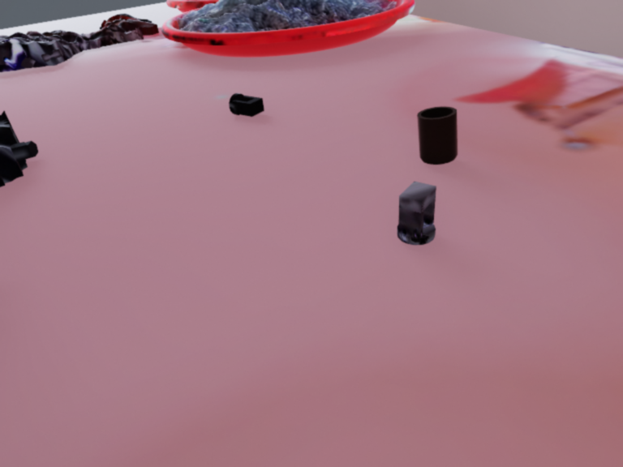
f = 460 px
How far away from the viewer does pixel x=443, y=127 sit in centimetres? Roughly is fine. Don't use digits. Seventeen centimetres
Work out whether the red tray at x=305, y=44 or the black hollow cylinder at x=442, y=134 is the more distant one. The red tray
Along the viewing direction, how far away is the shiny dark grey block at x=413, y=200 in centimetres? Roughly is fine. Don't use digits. Thirteen centimetres
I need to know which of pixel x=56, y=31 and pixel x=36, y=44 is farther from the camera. Pixel x=56, y=31
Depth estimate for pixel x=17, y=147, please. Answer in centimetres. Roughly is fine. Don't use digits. Twenty-one centimetres
